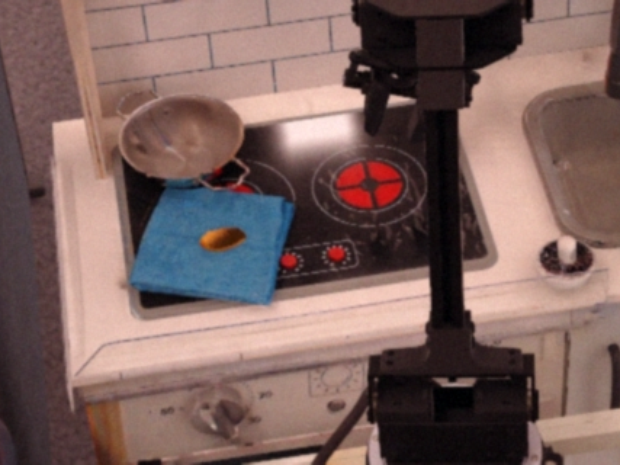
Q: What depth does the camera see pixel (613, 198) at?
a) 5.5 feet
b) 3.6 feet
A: a) 5.5 feet
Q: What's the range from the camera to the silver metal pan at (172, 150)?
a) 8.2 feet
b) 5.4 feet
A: b) 5.4 feet
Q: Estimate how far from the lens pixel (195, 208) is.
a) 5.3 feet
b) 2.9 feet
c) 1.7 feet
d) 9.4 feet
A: a) 5.3 feet
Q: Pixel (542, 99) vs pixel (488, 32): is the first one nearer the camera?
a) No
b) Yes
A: a) No
